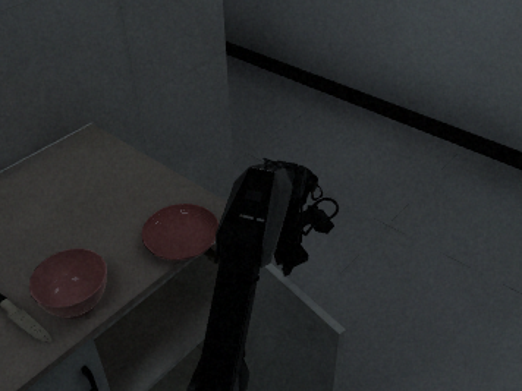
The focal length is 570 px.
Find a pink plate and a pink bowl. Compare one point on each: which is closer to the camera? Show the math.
Pink plate: at (182, 224), depth ≈ 130.5 cm
Pink bowl: at (68, 292), depth ≈ 116.1 cm
Comparison: 116.1 < 130.5
Closer to the camera: pink bowl
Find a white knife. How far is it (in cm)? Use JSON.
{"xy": [16, 317], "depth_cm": 111.6}
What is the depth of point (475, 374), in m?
1.848
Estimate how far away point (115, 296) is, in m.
1.156
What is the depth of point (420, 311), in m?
2.050
